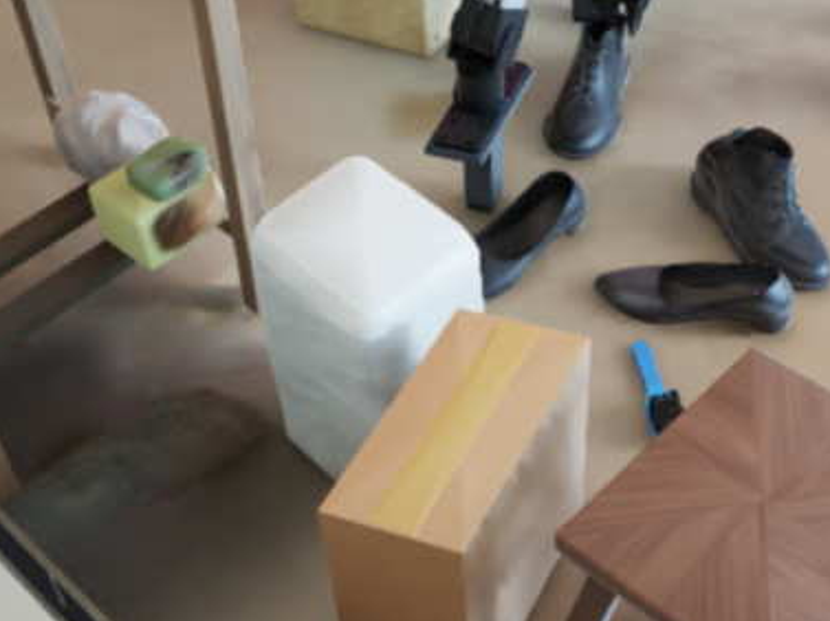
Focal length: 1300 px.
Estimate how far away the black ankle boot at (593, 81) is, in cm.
199.5
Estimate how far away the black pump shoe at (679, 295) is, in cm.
163.8
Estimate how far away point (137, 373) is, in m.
1.73
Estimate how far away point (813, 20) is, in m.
2.13
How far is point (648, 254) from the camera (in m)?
1.79
